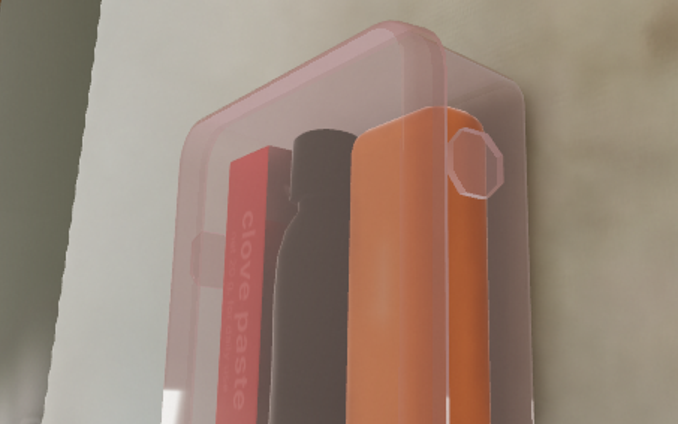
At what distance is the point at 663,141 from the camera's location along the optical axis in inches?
6.97

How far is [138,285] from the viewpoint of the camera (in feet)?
1.231

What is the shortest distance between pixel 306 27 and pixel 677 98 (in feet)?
0.489

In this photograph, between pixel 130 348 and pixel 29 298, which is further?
pixel 29 298

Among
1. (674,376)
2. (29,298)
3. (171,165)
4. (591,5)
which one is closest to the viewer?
(674,376)

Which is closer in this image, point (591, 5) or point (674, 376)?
point (674, 376)

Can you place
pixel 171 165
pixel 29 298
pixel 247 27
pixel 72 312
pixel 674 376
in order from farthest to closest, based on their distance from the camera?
pixel 29 298
pixel 72 312
pixel 171 165
pixel 247 27
pixel 674 376

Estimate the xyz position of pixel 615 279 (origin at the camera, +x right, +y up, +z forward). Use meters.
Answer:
(0.056, -0.014, 0.181)

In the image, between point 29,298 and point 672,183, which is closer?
point 672,183

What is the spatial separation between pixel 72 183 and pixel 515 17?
51.2cm

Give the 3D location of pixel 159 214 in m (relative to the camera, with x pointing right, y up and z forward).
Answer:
(-0.076, -0.001, 0.369)

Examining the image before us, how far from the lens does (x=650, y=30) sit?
184 mm

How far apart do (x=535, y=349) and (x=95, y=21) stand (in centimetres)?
57.0

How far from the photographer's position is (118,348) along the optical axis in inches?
15.01

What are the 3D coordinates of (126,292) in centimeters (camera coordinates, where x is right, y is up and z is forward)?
(-9.4, -3.6, 38.4)

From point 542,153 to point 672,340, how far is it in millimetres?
53

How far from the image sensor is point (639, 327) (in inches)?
6.89

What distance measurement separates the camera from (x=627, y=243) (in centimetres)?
18.0

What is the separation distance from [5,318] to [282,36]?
0.540 metres

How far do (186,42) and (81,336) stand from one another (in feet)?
0.496

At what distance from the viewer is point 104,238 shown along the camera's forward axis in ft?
1.366

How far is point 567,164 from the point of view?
196 millimetres

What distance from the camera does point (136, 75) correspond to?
416 millimetres
